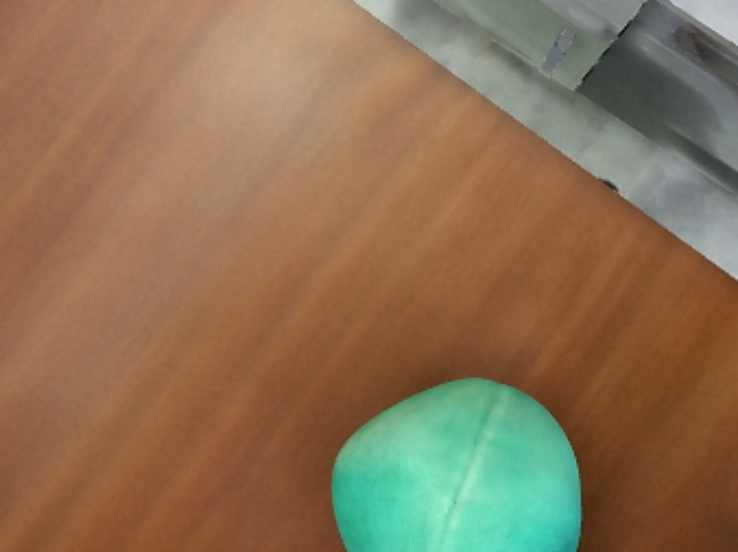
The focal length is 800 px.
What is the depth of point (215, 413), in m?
0.235
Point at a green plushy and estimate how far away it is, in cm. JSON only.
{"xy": [470, 468], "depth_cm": 17.8}
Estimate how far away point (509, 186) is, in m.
0.236
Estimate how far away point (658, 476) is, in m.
0.235
